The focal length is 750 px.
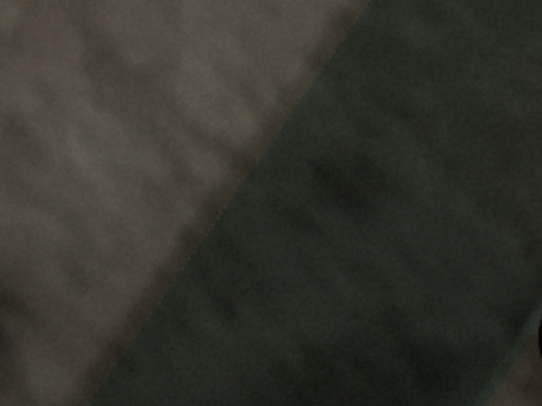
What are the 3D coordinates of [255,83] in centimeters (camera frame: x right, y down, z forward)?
(-0.3, -1.9, 11.6)

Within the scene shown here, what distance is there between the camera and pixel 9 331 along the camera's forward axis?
117mm

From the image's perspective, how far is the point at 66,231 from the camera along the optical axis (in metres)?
0.116

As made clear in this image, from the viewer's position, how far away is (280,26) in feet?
0.381

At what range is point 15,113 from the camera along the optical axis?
115 mm

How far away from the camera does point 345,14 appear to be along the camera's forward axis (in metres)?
0.116

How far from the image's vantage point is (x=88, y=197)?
4.57 inches

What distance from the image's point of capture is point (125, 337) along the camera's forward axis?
0.386ft

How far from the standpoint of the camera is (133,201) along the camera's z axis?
4.59 inches

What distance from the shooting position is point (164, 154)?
11.6cm

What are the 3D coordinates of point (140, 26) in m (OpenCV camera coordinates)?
(-0.021, -0.028, 0.115)
